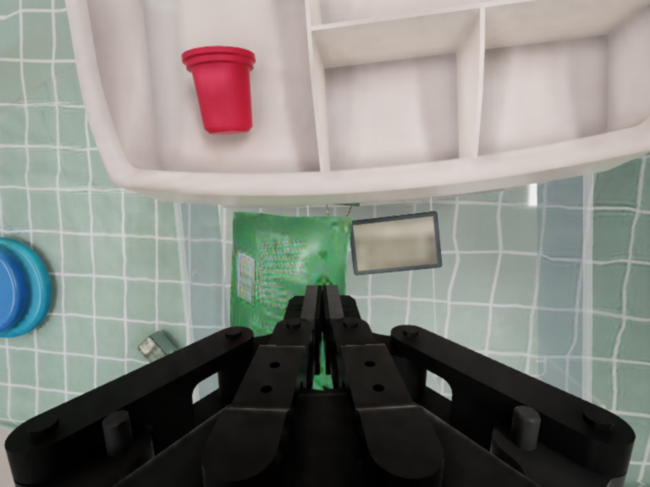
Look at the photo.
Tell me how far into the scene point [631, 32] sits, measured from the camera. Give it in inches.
5
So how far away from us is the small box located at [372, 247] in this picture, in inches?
8
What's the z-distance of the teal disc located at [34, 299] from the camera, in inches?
15
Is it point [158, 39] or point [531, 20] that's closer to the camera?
point [531, 20]
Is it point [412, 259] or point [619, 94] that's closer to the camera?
point [619, 94]
